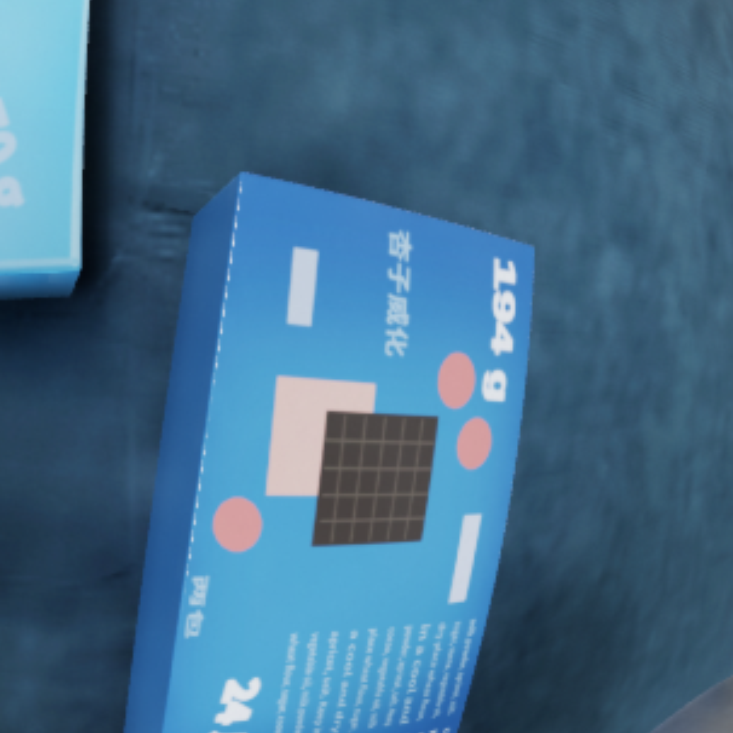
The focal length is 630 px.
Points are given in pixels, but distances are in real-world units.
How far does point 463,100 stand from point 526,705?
0.891 ft

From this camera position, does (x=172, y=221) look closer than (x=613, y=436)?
Yes

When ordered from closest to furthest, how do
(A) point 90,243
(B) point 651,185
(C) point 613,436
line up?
(A) point 90,243
(C) point 613,436
(B) point 651,185

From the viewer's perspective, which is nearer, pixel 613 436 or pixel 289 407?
pixel 289 407

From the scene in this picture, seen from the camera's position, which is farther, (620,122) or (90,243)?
(620,122)

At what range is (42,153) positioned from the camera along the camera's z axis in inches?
4.82

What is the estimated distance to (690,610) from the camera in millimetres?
337

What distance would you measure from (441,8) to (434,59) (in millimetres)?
29

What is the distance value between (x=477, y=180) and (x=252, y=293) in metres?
0.137

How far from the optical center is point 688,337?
324mm

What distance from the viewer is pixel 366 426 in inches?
6.48

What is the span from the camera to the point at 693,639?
34.3 centimetres

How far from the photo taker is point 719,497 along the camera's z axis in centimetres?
34.6

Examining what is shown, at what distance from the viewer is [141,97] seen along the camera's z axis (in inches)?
7.19

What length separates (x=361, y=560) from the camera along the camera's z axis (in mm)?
164

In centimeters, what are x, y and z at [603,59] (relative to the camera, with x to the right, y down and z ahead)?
(13.5, -15.9, 29.9)

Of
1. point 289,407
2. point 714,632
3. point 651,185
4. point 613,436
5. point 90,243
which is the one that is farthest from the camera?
point 714,632

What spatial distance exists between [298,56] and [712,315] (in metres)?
0.275

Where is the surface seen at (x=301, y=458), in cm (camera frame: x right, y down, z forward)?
(-1.6, 2.3, 15.5)

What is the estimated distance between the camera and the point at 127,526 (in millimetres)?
181

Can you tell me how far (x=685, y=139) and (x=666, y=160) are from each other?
3.3cm

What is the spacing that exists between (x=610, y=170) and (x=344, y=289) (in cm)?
20.1

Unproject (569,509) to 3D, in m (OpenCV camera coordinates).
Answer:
(0.094, 0.064, 0.275)
